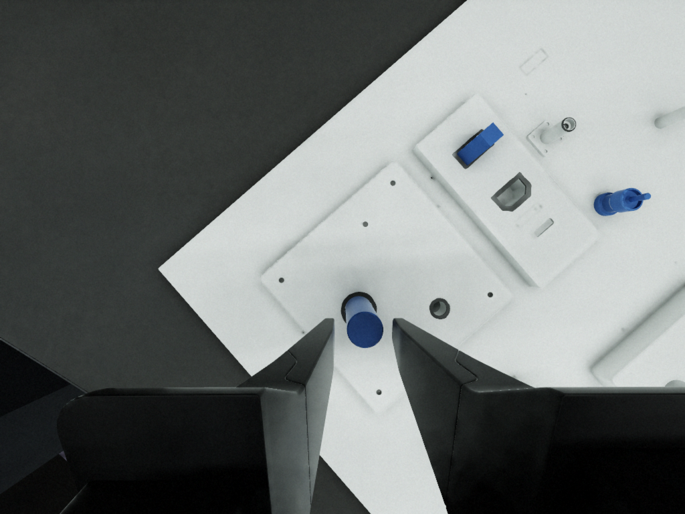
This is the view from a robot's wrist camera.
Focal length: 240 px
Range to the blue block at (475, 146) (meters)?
0.135 meters
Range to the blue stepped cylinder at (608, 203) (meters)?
0.148 meters
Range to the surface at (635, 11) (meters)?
0.156 meters
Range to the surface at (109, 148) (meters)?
0.162 meters
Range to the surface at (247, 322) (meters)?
0.154 meters
